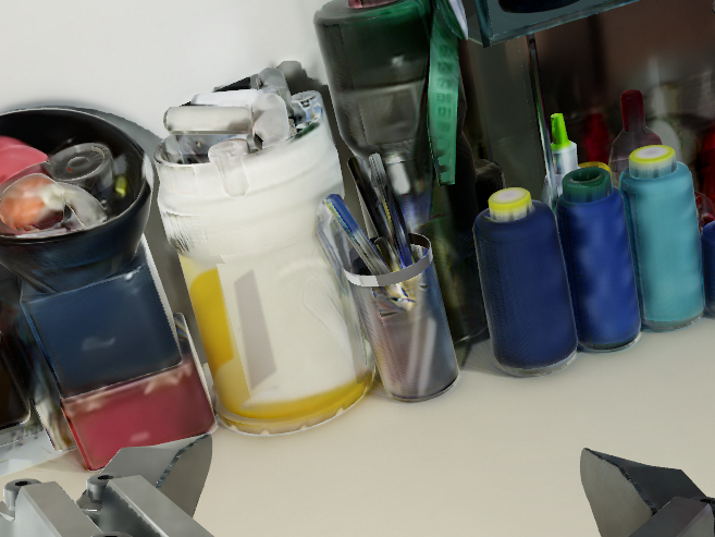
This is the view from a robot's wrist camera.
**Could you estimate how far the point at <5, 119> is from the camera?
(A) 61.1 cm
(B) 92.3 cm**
(A)

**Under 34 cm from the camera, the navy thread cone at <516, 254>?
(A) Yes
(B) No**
(B)

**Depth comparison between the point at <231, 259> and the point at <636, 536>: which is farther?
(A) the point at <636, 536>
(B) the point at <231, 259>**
(B)

